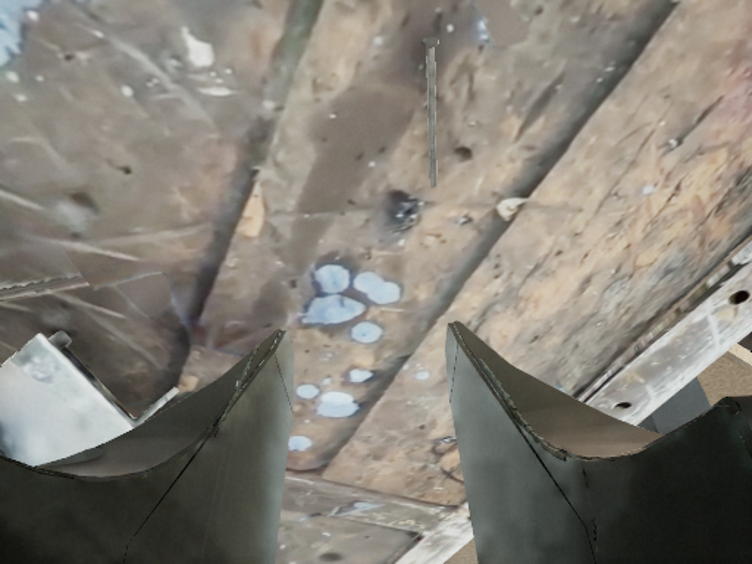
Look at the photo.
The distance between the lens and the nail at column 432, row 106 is 16.5 centimeters.
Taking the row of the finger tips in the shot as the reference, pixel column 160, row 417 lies below it.
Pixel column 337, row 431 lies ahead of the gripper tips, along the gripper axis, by 3.9 centimeters.
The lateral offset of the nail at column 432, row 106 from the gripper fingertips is 1.8 centimeters to the right.
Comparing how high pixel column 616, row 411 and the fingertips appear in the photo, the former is lower.
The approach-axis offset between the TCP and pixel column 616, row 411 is 3.8 centimeters.
